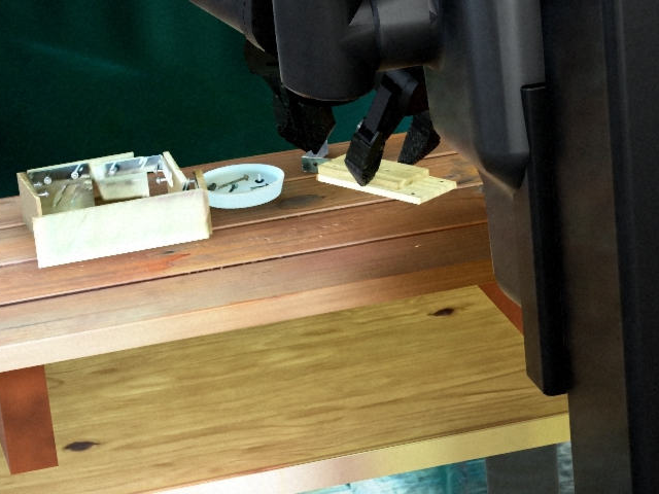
Report the depth value at the light wooden block at (387, 175). In feet, please. Round it. Just the number. 9
For this image, determine the depth of the spot at (639, 135). In feet, please. Round it. Just the number. 7
What depth does the camera see the spot at (649, 485) at? In feet, please. Round it. Just the number. 7
Estimate how far the spot at (640, 292) lies from the drilled wooden board at (406, 193) in the physical scene. In feet, please. Round it. Just the number. 2
What depth would a depth sensor at the camera report for the drilled wooden board at (406, 193)? In feet, please. Round it. Just the number. 9
Depth estimate for the spot at (548, 42), please. In feet, please. Round it. Just the number. 7
Are the camera and the spot at (289, 29) more than 10 feet apart? Write 1 for yes and 0 for no. 0
